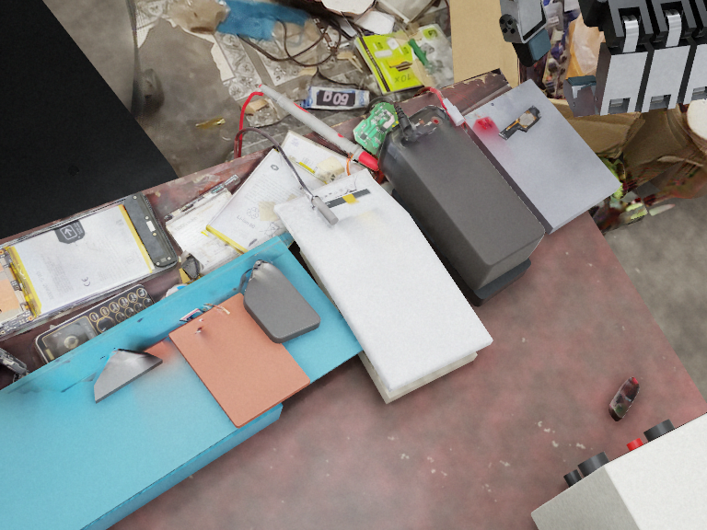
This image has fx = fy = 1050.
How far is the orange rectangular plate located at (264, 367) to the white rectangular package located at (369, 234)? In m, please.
0.140m

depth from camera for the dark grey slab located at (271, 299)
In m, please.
0.809m

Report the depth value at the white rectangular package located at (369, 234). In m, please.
0.840m

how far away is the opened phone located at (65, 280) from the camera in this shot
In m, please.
0.821m

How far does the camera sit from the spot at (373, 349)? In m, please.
0.794m

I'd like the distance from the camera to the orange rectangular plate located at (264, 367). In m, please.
0.783m

